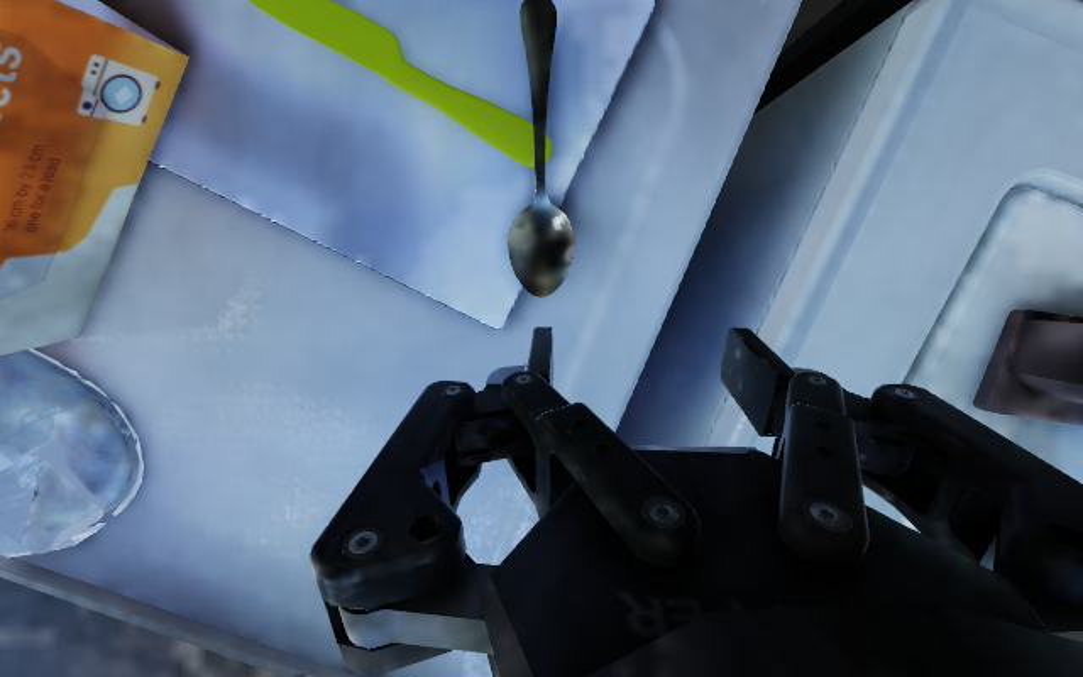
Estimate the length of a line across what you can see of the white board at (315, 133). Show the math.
Physical span ≈ 9.8 cm
Edge pixels: (273, 221), (351, 60)
Span in the image = √((351 - 273)² + (221 - 60)²) = 179 px
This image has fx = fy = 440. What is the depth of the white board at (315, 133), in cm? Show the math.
Distance = focal length × physical span / span in the image = 440 × 9.8 / 179 = 24.1 cm
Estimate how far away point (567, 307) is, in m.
0.260
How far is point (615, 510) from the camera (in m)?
0.073
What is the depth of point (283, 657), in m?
0.299
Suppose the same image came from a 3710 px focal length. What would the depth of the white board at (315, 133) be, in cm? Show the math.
Distance = focal length × physical span / span in the image = 3710 × 9.8 / 179 = 203.1 cm
